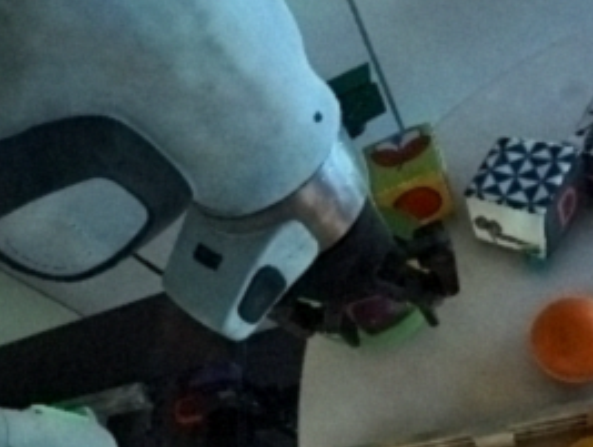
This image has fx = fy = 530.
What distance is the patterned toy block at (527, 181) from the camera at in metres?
0.507
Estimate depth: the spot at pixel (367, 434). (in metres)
0.514
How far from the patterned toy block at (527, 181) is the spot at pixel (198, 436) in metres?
0.452
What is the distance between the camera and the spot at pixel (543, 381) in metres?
0.476
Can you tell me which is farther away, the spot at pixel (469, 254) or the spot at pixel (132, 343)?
spot at pixel (132, 343)
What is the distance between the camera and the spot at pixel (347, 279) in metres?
0.311
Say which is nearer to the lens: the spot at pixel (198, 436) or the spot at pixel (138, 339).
spot at pixel (198, 436)
